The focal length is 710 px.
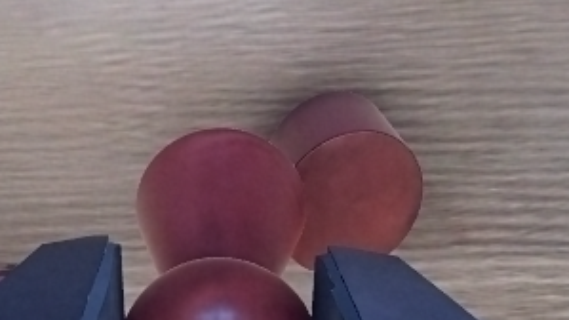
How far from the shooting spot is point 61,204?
218 mm

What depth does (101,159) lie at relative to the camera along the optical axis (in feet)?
0.704

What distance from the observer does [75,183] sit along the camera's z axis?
0.216 meters

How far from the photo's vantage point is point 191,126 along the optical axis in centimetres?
21.4

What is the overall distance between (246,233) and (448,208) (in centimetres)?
12.0

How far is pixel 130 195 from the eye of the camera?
21.9 centimetres

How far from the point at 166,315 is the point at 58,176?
0.132m

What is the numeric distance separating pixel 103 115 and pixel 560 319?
16.7 centimetres

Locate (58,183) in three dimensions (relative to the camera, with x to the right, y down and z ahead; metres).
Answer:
(-0.071, 0.007, 0.216)

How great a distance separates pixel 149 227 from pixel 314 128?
6.3 cm

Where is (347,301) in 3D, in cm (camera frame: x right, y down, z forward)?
(0.8, 1.8, 8.9)

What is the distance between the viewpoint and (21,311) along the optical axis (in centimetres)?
7.9

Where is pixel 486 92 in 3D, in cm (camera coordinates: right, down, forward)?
(5.9, -2.0, 21.9)

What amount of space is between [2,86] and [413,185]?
122mm

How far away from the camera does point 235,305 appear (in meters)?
0.095

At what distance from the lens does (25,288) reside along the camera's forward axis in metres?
0.085

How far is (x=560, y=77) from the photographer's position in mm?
220
